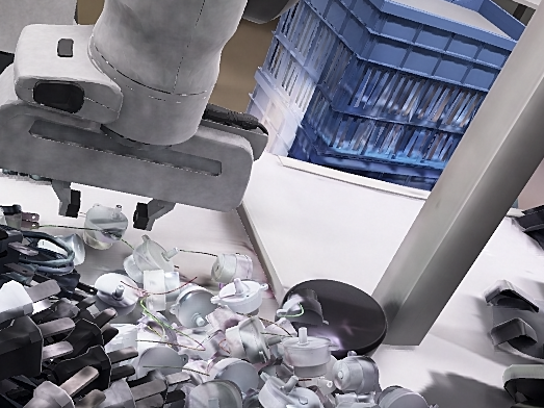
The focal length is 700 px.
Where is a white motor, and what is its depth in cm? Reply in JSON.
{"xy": [100, 215], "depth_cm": 59.3}
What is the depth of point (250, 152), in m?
0.559
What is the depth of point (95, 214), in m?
0.591
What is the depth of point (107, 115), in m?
0.478
